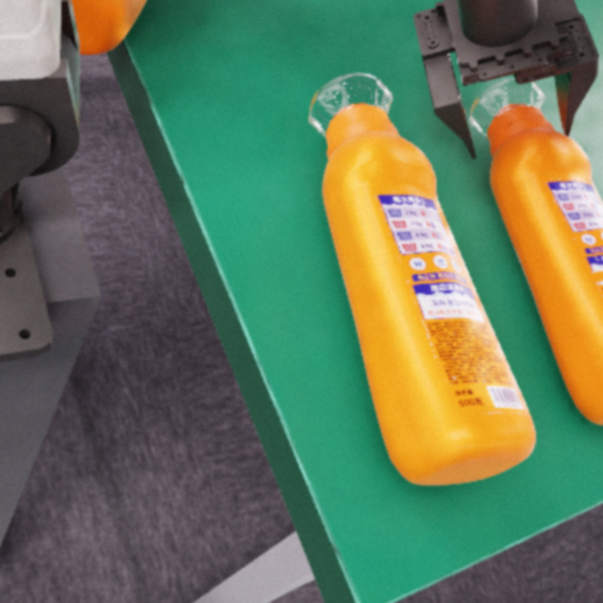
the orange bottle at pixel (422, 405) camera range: 43.8 centimeters
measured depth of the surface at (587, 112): 80.0 centimeters
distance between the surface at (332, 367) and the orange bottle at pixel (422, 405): 8.0 centimeters
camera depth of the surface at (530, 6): 55.1 centimeters
